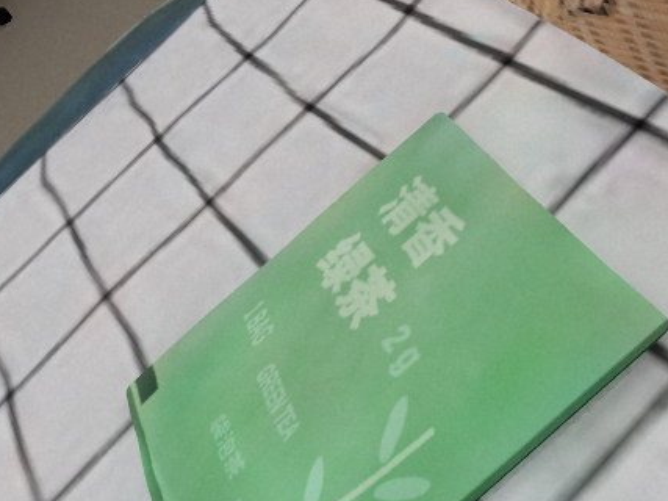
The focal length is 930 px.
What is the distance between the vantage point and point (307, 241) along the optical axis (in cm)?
21.5

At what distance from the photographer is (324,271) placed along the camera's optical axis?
0.203 m

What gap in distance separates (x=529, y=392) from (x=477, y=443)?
0.012 metres

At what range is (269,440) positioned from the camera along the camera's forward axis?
0.598 feet

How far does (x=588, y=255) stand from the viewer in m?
0.165

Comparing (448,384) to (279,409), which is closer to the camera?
(448,384)

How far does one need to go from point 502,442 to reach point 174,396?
8.4 centimetres

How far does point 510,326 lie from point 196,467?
7.2 centimetres

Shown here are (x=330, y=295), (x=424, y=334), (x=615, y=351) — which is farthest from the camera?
(x=330, y=295)

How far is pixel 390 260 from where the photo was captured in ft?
0.634

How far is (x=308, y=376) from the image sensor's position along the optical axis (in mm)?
186

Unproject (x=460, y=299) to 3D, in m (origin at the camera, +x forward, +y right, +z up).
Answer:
(0.176, 0.024, -0.009)

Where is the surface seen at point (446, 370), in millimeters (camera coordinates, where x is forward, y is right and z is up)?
(167, 20, -22)

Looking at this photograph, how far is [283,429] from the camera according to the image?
18.2cm

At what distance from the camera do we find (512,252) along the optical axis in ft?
0.577

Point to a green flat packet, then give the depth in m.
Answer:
(348, 335), 0.186 m

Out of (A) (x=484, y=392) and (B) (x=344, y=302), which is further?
(B) (x=344, y=302)
